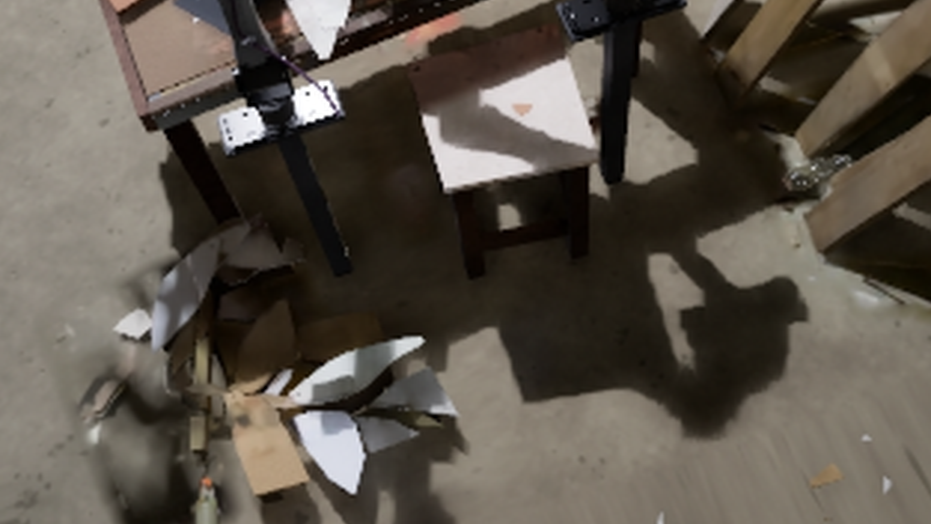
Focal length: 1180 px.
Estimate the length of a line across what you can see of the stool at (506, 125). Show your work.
Physical size: about 42.6 cm
Edge pixels: (483, 42), (538, 240)
Apparent size = sqrt((538 - 483)^2 + (240 - 42)^2) = 205 px
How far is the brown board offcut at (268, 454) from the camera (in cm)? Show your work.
Physical size: about 19.9 cm
Edge pixels: (246, 396), (282, 489)
Apparent size = sqrt((282 - 246)^2 + (489 - 396)^2) = 100 px
Distance from the camera = focal length * physical size / apparent size = 1180 * 19.9 / 100 = 234.8 cm
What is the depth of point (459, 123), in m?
2.18
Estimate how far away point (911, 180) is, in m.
2.22
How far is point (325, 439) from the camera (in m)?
2.28
